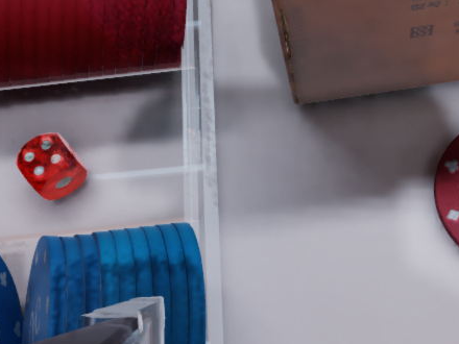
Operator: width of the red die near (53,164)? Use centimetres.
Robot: The span of the red die near (53,164) from edge to edge is 1.2 centimetres.
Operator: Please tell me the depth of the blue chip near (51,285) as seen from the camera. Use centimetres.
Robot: The range from the camera to the blue chip near (51,285) is 12.5 centimetres.
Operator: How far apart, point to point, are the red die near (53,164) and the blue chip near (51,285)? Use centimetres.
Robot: Going straight from the red die near (53,164) to the blue chip near (51,285) covers 4.2 centimetres.
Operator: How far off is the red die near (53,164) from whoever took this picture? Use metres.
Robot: From where the picture was taken, the red die near (53,164) is about 0.160 metres away.
